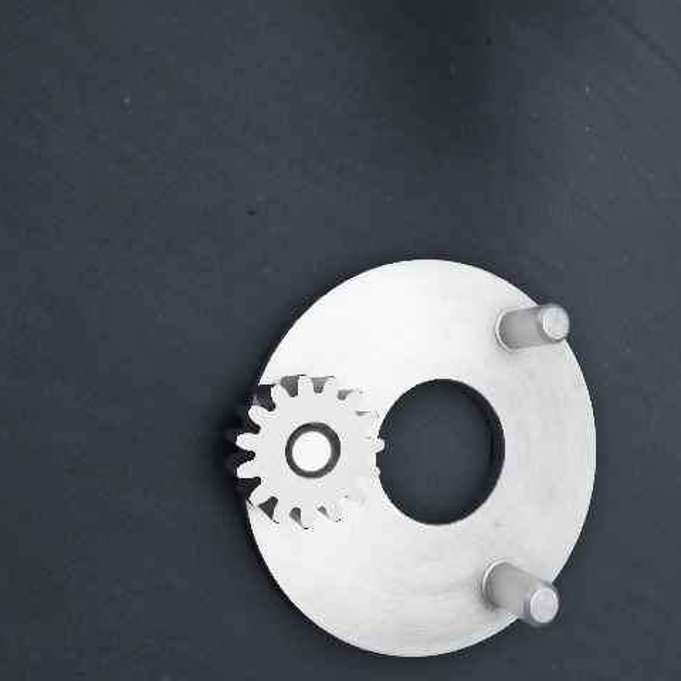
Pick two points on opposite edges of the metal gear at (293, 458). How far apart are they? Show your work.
True size ~ 4.1 cm
Endpoints: (248, 502), (361, 396)
Size in pixels = sqrt((361 - 248)**2 + (502 - 396)**2) = 155 px
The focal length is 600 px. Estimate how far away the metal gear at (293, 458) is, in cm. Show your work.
Distance from the camera = focal length * true size / size in pixels = 600 * 4.1 / 155 = 15.9 cm
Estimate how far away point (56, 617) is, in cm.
16.5
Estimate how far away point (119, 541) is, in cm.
17.3
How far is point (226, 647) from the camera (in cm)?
18.3
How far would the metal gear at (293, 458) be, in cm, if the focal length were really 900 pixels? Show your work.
Distance from the camera = focal length * true size / size in pixels = 900 * 4.1 / 155 = 23.8 cm
